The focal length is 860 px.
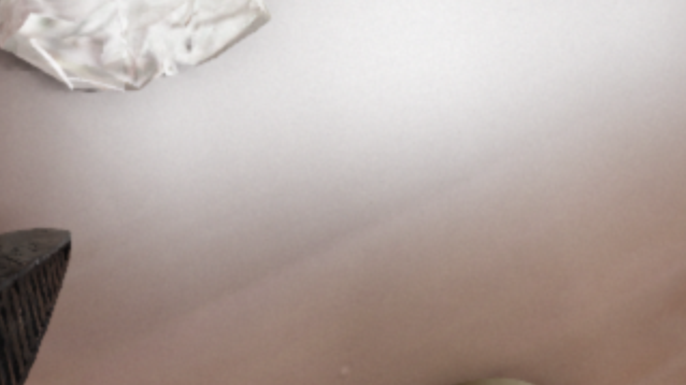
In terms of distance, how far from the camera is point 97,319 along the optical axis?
0.860 ft

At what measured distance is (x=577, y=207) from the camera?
302mm

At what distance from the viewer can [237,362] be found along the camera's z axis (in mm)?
275

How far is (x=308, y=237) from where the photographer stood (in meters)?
0.28

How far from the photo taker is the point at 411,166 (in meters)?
0.28

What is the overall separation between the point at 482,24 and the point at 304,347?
0.12m

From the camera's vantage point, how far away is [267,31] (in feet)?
0.87

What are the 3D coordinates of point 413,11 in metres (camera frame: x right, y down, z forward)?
(0.023, -0.059, 0.276)

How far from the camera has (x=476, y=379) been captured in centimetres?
29.8

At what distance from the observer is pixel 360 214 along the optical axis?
28.0cm

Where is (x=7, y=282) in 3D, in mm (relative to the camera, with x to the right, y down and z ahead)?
(-58, 15, 154)

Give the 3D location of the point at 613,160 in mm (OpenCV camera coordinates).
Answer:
(98, -12, 304)

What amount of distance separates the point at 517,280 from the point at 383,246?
0.05m

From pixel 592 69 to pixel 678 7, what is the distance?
0.04 m

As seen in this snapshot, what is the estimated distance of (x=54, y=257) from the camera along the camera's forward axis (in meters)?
0.18
